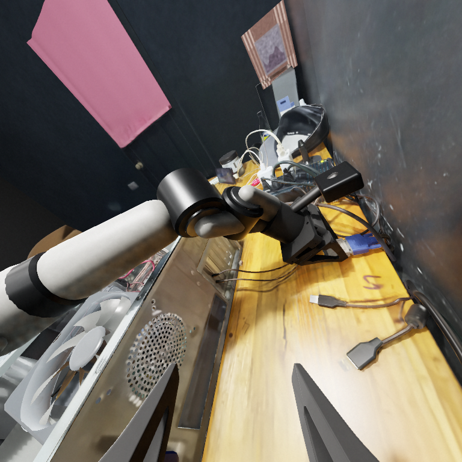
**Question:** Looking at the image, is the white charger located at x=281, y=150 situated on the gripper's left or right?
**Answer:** right

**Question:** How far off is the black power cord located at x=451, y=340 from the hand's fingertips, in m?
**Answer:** 0.234 m

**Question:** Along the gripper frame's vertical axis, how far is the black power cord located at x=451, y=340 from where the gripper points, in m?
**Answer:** down by 0.058 m

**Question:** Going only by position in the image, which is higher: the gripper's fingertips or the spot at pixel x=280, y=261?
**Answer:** the spot at pixel x=280, y=261

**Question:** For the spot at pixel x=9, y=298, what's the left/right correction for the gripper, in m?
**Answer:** left by 0.187 m

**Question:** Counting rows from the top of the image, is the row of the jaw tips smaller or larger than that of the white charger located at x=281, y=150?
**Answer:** larger

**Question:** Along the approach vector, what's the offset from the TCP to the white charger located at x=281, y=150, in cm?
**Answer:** 38.8 cm

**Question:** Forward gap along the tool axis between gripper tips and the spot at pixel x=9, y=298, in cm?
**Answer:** 5.2 cm

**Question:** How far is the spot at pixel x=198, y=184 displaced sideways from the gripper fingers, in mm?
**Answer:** left by 36 mm

